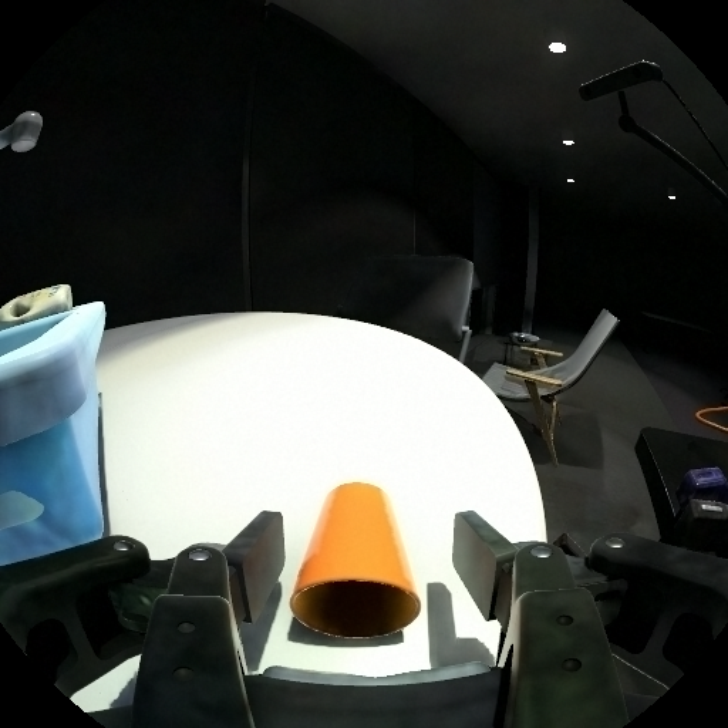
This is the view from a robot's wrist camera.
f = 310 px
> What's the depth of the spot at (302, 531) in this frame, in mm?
127 millimeters or so.
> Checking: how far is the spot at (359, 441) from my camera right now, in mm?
Somewhere near 201 millimeters.
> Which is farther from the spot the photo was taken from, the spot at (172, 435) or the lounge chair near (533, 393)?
The lounge chair near (533, 393) sits farther back.
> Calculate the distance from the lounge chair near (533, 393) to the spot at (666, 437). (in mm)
The distance is about 1507 millimeters.
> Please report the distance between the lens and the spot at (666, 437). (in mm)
About 226 millimeters from the camera.
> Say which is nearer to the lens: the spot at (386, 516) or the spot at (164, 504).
That's the spot at (386, 516).
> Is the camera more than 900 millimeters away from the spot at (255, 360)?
No.
